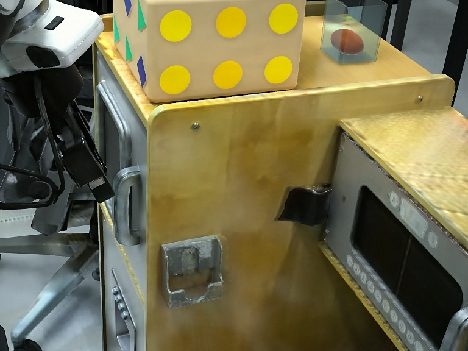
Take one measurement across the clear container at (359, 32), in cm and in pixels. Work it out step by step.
Actual size ≈ 7.7 cm
Opposite edges: (322, 28), (381, 35)
Size in pixels = √((381 - 322)² + (35 - 28)²) = 59 px
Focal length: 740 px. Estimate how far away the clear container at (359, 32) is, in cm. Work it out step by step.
Distance = focal length × actual size / size in pixels = 740 × 7.7 / 59 = 96.6 cm
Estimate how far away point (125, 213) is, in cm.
86.6
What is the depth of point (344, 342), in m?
1.081
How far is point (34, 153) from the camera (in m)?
1.650
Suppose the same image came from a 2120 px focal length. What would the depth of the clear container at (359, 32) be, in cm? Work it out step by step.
Distance = focal length × actual size / size in pixels = 2120 × 7.7 / 59 = 276.7 cm
